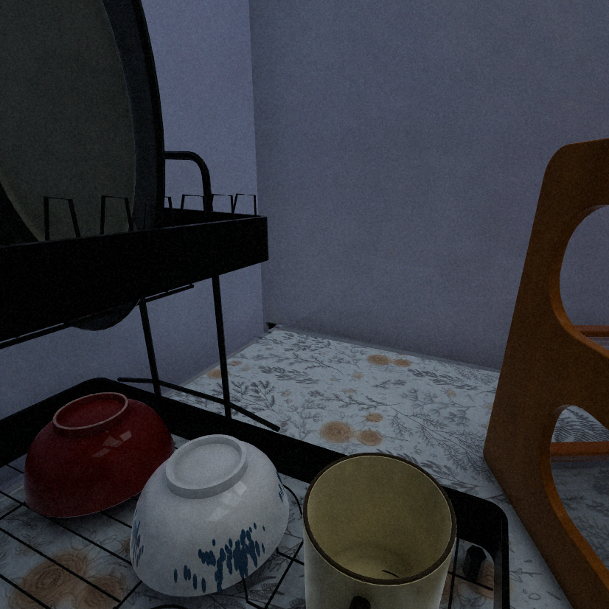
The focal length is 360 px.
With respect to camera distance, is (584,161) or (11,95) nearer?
(584,161)

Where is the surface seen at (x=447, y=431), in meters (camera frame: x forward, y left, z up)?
(0.406, -0.177, -0.155)

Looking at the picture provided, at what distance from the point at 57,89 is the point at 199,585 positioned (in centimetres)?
30.7

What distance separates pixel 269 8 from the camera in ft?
1.98

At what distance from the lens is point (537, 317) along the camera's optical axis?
0.27 metres

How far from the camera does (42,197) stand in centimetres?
26.9

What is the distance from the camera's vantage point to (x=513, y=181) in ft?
1.61

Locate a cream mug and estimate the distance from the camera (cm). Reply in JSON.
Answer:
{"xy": [354, 514], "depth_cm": 23.6}

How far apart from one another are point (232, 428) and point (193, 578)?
0.13 meters

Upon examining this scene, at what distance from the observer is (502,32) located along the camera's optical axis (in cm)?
45.7

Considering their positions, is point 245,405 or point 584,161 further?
point 245,405

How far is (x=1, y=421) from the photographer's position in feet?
1.17

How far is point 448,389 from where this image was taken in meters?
0.49

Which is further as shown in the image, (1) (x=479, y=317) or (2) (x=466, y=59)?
(1) (x=479, y=317)

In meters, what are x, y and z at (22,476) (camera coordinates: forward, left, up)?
(0.422, 0.297, -0.188)

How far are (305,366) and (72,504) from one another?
33.6 centimetres

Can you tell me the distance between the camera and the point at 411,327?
2.068 ft

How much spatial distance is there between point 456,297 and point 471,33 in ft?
1.21

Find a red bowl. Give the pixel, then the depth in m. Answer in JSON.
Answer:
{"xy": [108, 430], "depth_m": 0.319}
